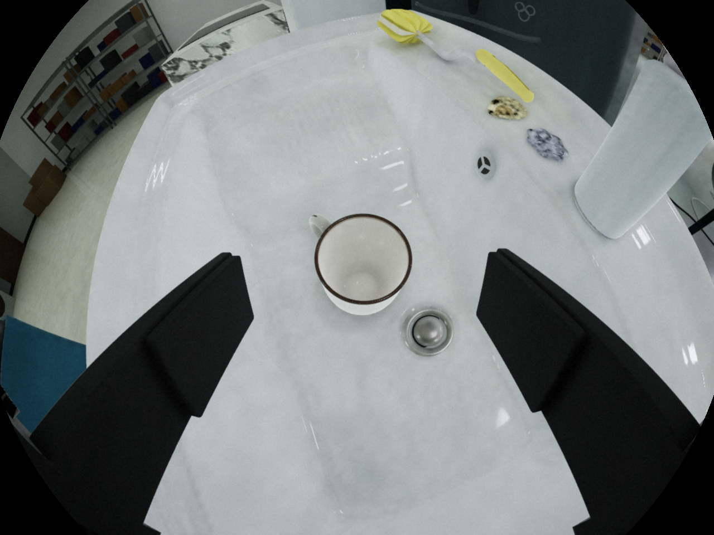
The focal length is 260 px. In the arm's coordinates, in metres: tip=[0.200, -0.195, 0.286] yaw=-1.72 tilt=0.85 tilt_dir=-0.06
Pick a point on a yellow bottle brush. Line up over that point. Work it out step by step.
Yellow bottle brush: at (395, 19)
Where the gripper would land: (384, 354)
Error right in the picture ≈ 0.051 m
Error up in the picture ≈ 0.370 m
Picture right, in the arm's axes = (cos(yaw), sin(yaw)) = (cos(-1.72), sin(-1.72)) = (-0.149, -0.989)
Picture up, in the arm's axes = (-sin(yaw), cos(yaw)) = (0.989, -0.149)
Move = error right × picture right + error up × picture up = 0.051 × (-0.149, -0.989) + 0.370 × (0.989, -0.149) = (0.358, -0.106) m
Target = tip + move = (0.200, -0.195) + (0.358, -0.106) = (0.558, -0.301) m
Distance to move = √(0.358² + (-0.106)²) = 0.373 m
Lined up before the move (within 0.02 m)? 0.373 ≥ 0.02, so no
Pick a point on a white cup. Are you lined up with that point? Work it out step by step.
White cup: at (348, 264)
Where the gripper would land: (384, 354)
Error right in the picture ≈ -0.036 m
Error up in the picture ≈ 0.096 m
Picture right, in the arm's axes = (cos(yaw), sin(yaw)) = (cos(-1.72), sin(-1.72)) = (-0.149, -0.989)
Picture up, in the arm's axes = (-sin(yaw), cos(yaw)) = (0.989, -0.149)
Move = error right × picture right + error up × picture up = -0.036 × (-0.149, -0.989) + 0.096 × (0.989, -0.149) = (0.100, 0.021) m
Target = tip + move = (0.200, -0.195) + (0.100, 0.021) = (0.300, -0.174) m
Distance to move = √(0.100² + 0.021²) = 0.102 m
Lined up (within 0.02 m)? 0.102 ≥ 0.02, so no
